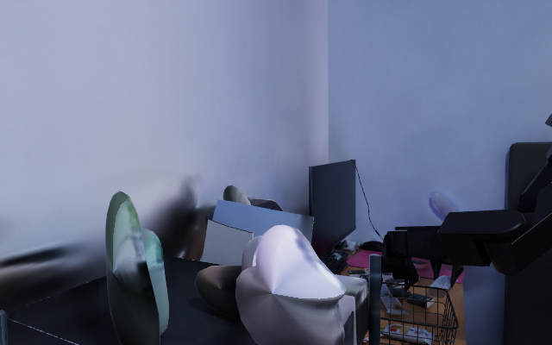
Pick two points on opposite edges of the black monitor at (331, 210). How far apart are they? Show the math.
True size ≈ 32.9 cm
Endpoints: (331, 163), (332, 248)
Apparent size = √((332 − 331)² + (248 − 163)²) = 85 px
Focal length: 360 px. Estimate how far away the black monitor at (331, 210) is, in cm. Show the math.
Distance from the camera = focal length × true size / apparent size = 360 × 32.9 / 85 = 139.3 cm
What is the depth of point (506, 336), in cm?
148.9
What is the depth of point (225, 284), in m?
0.57
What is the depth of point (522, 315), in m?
1.45
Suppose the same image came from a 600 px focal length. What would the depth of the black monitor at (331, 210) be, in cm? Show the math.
Distance from the camera = focal length × true size / apparent size = 600 × 32.9 / 85 = 232.2 cm
